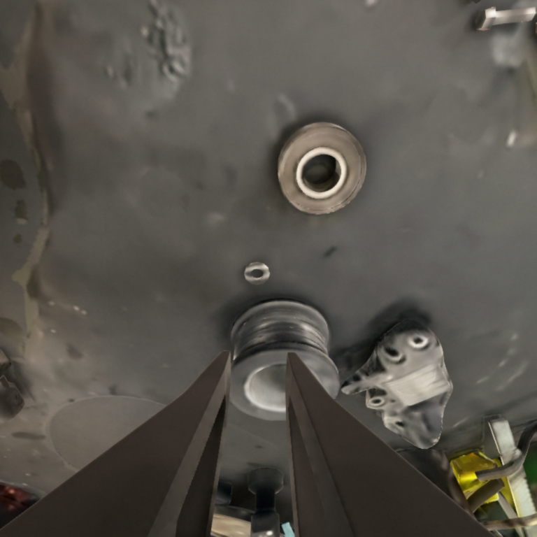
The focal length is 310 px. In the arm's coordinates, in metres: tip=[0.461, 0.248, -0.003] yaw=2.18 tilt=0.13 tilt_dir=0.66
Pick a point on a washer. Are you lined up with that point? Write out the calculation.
Washer: at (266, 273)
Spot straight below the gripper: (261, 274)
Error right in the picture ≈ 0.003 m
Error up in the picture ≈ 0.003 m
Picture right, in the arm's axes = (cos(yaw), sin(yaw)) = (cos(2.18), sin(2.18)) = (-0.572, 0.820)
Picture up, in the arm's axes = (-sin(yaw), cos(yaw)) = (-0.820, -0.572)
Move = error right · picture right + error up · picture up = 0.003 · (-0.572, 0.820) + 0.003 · (-0.820, -0.572) = (-0.004, 0.001) m
Target = tip + move = (0.461, 0.248) + (-0.004, 0.001) = (0.457, 0.249) m
Distance to move = √((-0.004)² + 0.001²) = 0.004 m
Lined up (within 0.02 m)? 0.004 < 0.02, so yes
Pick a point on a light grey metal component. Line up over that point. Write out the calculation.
Light grey metal component: at (398, 384)
Spot straight below the gripper: (261, 274)
Error right in the picture ≈ 0.081 m
Error up in the picture ≈ -0.057 m
Picture right, in the arm's axes = (cos(yaw), sin(yaw)) = (cos(2.18), sin(2.18)) = (-0.572, 0.820)
Picture up, in the arm's axes = (-sin(yaw), cos(yaw)) = (-0.820, -0.572)
Move = error right · picture right + error up · picture up = 0.081 · (-0.572, 0.820) + (-0.057) · (-0.820, -0.572) = (0.000, 0.099) m
Target = tip + move = (0.461, 0.248) + (0.000, 0.099) = (0.461, 0.347) m
Distance to move = √(0.000² + 0.099²) = 0.099 m
Lined up before moving (within 0.02 m)? 0.099 ≥ 0.02, so no
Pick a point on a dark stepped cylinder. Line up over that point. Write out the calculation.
Dark stepped cylinder: at (264, 513)
Spot straight below the gripper: (261, 274)
Error right in the picture ≈ 0.010 m
Error up in the picture ≈ -0.203 m
Picture right, in the arm's axes = (cos(yaw), sin(yaw)) = (cos(2.18), sin(2.18)) = (-0.572, 0.820)
Picture up, in the arm's axes = (-sin(yaw), cos(yaw)) = (-0.820, -0.572)
Move = error right · picture right + error up · picture up = 0.010 · (-0.572, 0.820) + (-0.203) · (-0.820, -0.572) = (0.161, 0.124) m
Target = tip + move = (0.461, 0.248) + (0.161, 0.124) = (0.622, 0.372) m
Distance to move = √(0.161² + 0.124²) = 0.203 m
Lined up before moving (within 0.02 m)? 0.203 ≥ 0.02, so no
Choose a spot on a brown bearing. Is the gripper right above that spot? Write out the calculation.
Brown bearing: at (312, 196)
Spot straight below the gripper: (261, 274)
Error right in the picture ≈ 0.020 m
Error up in the picture ≈ 0.047 m
Picture right, in the arm's axes = (cos(yaw), sin(yaw)) = (cos(2.18), sin(2.18)) = (-0.572, 0.820)
Picture up, in the arm's axes = (-sin(yaw), cos(yaw)) = (-0.820, -0.572)
Move = error right · picture right + error up · picture up = 0.020 · (-0.572, 0.820) + 0.047 · (-0.820, -0.572) = (-0.050, -0.010) m
Target = tip + move = (0.461, 0.248) + (-0.050, -0.010) = (0.411, 0.238) m
Distance to move = √((-0.050)² + (-0.010)²) = 0.051 m
Lined up (within 0.02 m)? 0.051 ≥ 0.02, so no
